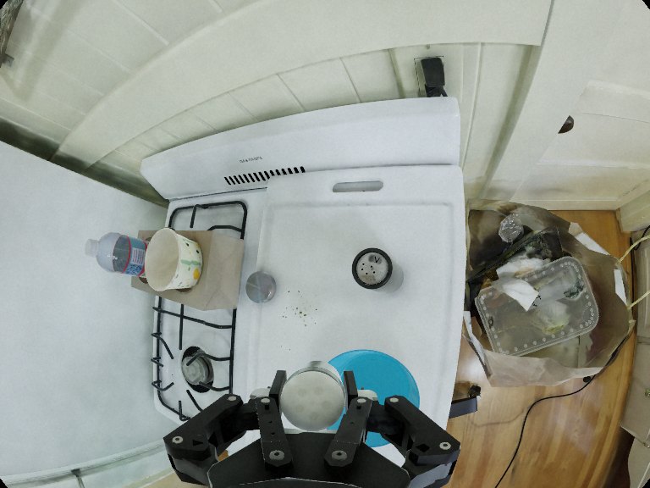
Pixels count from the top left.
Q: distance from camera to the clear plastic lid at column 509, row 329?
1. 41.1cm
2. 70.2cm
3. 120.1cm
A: 1.
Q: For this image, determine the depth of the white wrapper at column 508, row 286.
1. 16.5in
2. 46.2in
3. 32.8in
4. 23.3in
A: 1.
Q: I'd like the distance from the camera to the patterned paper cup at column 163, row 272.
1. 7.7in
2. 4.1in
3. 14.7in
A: 3.
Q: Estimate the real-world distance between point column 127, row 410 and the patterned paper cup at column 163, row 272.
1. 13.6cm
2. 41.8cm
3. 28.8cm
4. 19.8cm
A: 2.
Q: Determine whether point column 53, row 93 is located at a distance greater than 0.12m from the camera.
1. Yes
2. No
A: 1.
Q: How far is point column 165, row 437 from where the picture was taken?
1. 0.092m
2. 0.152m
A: 1.
